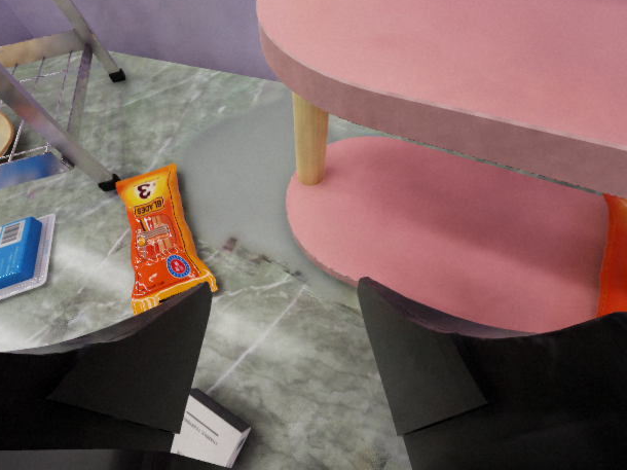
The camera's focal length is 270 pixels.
[INFO] required lateral move for the orange razor pack at (x=157, y=232): Left.
[INFO] lateral move to align with the spot at pixel (x=456, y=215): Right 7 inches.
[INFO] the orange razor pack at (x=157, y=232) observed depth: 11 inches.
